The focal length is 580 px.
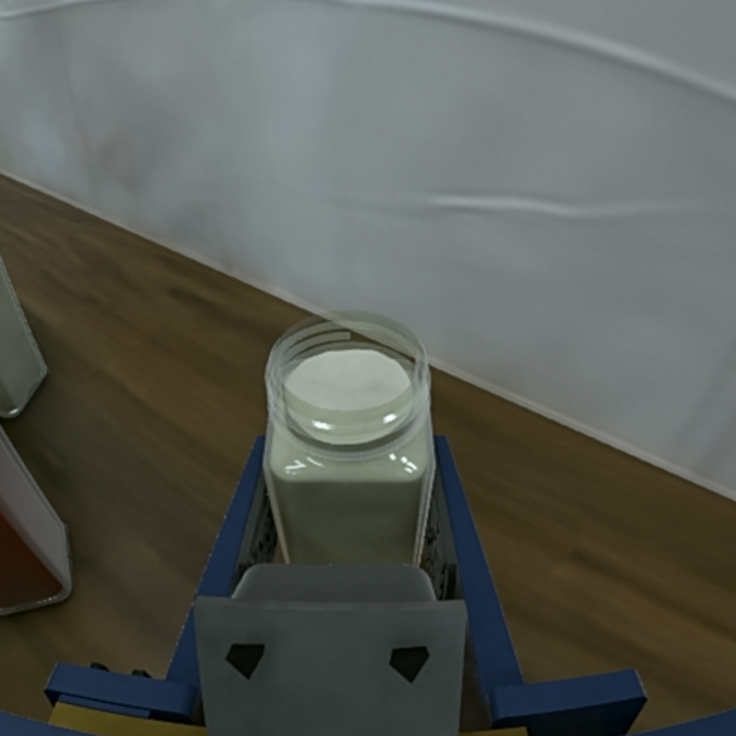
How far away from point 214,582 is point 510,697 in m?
0.06

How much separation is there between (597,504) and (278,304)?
204mm

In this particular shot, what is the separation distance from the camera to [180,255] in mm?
374

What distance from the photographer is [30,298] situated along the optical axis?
34.0cm

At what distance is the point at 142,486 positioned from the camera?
0.774ft

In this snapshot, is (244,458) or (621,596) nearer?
(621,596)

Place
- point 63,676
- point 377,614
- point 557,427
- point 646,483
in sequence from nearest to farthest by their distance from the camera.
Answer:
point 377,614, point 63,676, point 646,483, point 557,427

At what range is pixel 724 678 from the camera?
166 mm

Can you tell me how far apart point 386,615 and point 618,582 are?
0.18 metres

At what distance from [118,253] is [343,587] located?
0.37 meters

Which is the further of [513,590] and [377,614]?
[513,590]

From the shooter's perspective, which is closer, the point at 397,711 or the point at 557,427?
the point at 397,711

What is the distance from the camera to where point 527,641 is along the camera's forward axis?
18.7 centimetres

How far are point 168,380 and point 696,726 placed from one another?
270mm

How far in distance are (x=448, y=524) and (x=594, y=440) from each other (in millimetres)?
153

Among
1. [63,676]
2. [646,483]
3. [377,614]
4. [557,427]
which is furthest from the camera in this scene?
[557,427]

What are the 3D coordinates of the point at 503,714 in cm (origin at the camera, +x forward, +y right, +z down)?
(7.7, 2.1, 5.3)

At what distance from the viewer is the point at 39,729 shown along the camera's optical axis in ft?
0.21

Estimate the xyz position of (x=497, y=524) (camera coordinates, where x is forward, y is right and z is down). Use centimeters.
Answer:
(22.4, 5.2, 6.3)

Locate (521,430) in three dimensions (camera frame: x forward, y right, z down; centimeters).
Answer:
(26.0, 7.0, 2.9)

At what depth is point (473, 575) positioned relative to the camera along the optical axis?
0.11 meters

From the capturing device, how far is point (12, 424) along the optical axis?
259 mm

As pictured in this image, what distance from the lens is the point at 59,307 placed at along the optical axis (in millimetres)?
332
